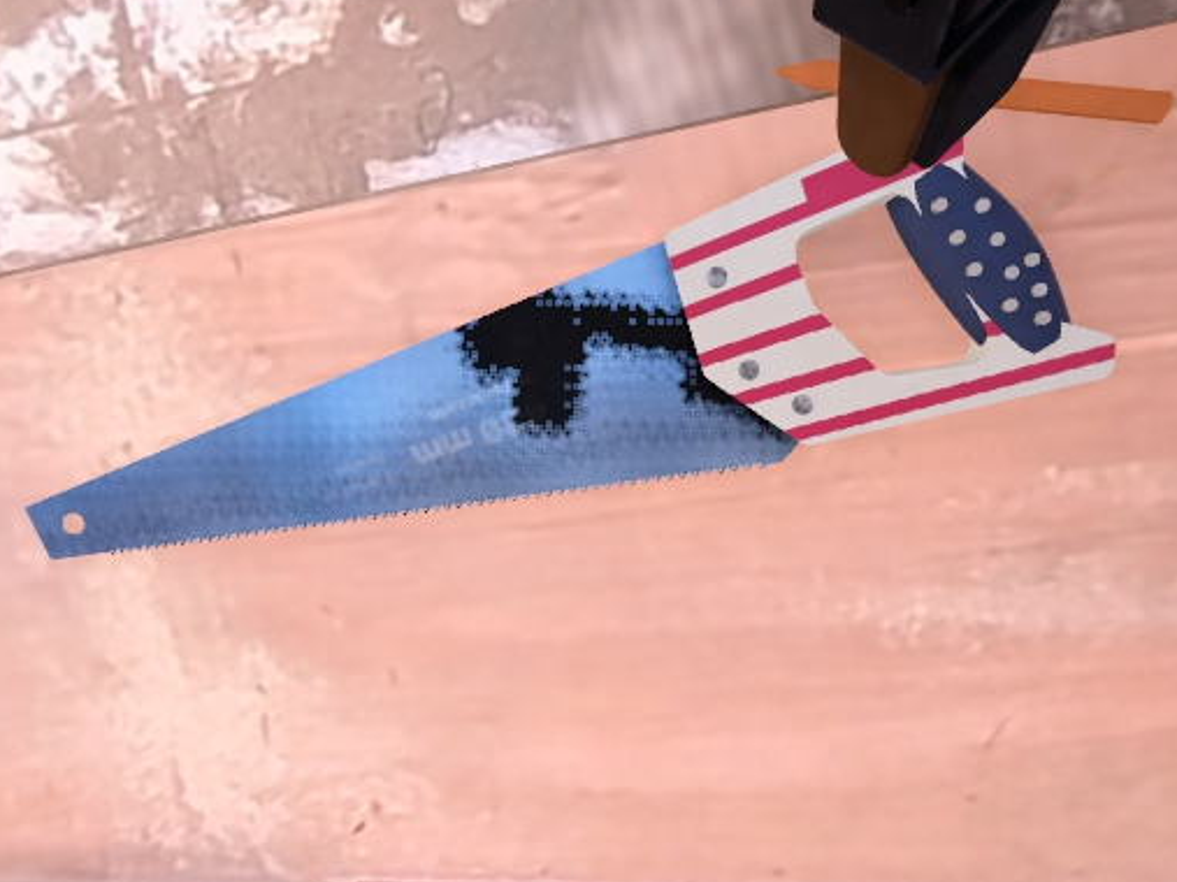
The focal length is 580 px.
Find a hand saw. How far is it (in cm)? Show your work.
Location: (611, 381)
Edges: (26, 512), (1041, 246)
Apparent size = √((1041 - 26)² + (512 - 246)²) = 1049 px
Physical size ≈ 53.3 cm
Depth = focal length × physical size / apparent size = 580 × 53.3 / 1049 = 29.5 cm
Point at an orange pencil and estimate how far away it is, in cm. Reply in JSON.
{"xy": [1110, 107], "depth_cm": 22.5}
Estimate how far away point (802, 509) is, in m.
0.282
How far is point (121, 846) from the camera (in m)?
0.401
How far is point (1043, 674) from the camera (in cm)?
28.0
